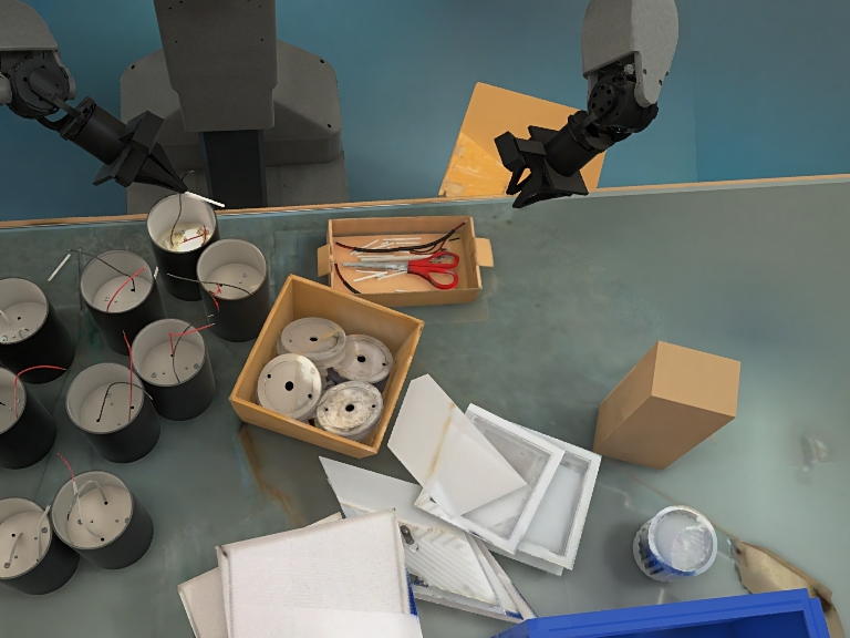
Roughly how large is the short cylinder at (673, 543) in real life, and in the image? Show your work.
Physical span ≈ 11.8 cm
Opposite edges: (633, 553), (714, 533)
Apparent span = √((714 − 633)² + (553 − 533)²) = 83 px
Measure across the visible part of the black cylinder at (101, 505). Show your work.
Physical span ≈ 10.4 cm
Opposite edges: (83, 557), (113, 474)
Apparent span = √((113 − 83)² + (557 − 474)²) = 88 px
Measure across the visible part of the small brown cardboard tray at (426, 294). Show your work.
Physical span ≈ 26.5 cm
Opposite edges: (317, 263), (492, 259)
Apparent span = √((492 − 317)² + (263 − 259)²) = 175 px
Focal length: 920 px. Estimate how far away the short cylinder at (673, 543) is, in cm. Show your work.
Distance = focal length × physical span ÷ apparent span = 920 × 11.8 ÷ 83 = 130.8 cm
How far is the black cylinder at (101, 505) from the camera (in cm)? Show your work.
Distance = focal length × physical span ÷ apparent span = 920 × 10.4 ÷ 88 = 108.7 cm
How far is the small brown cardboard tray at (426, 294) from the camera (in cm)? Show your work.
Distance = focal length × physical span ÷ apparent span = 920 × 26.5 ÷ 175 = 139.3 cm
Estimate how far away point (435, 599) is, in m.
1.19
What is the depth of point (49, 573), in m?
1.11
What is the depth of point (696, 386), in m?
1.13
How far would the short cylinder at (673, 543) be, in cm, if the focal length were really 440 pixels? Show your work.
Distance = focal length × physical span ÷ apparent span = 440 × 11.8 ÷ 83 = 62.6 cm
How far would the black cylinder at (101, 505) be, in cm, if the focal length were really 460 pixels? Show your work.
Distance = focal length × physical span ÷ apparent span = 460 × 10.4 ÷ 88 = 54.4 cm
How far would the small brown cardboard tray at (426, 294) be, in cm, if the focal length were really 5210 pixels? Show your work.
Distance = focal length × physical span ÷ apparent span = 5210 × 26.5 ÷ 175 = 788.9 cm
